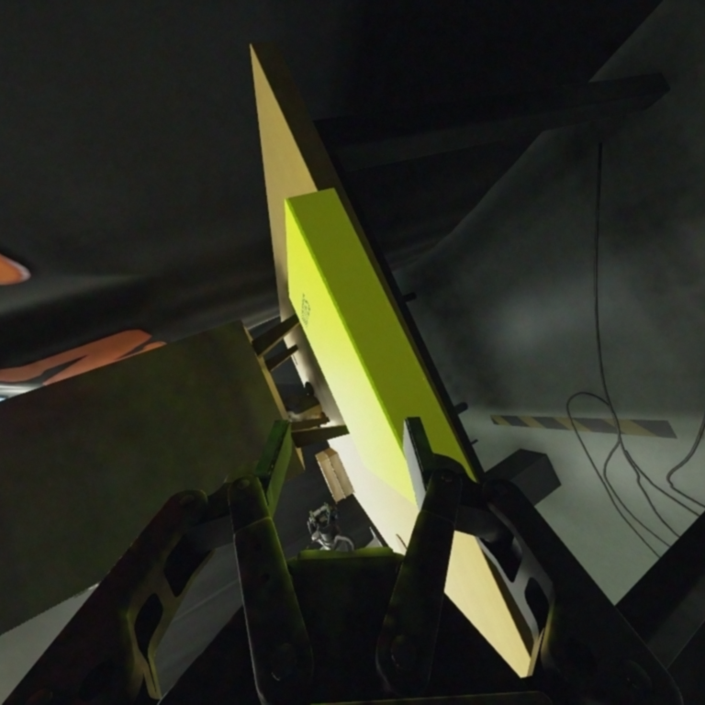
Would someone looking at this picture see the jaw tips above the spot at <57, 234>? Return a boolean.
False.
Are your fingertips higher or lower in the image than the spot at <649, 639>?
The fingertips are higher in the image.
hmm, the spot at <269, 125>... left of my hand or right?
Looks like left.
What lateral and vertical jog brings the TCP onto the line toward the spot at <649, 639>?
The offset is 32.2 cm to the right and 30.0 cm down.
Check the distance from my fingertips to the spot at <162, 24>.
The fingertips are 40.1 cm from the spot at <162, 24>.
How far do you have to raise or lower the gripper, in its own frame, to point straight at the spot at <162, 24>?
The up/down move of the end effector in its own frame that lines it up with the spot at <162, 24> is 28.6 cm up.
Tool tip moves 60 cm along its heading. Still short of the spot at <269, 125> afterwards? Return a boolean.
False
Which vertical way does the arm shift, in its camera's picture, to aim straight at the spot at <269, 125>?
Move up in the image.
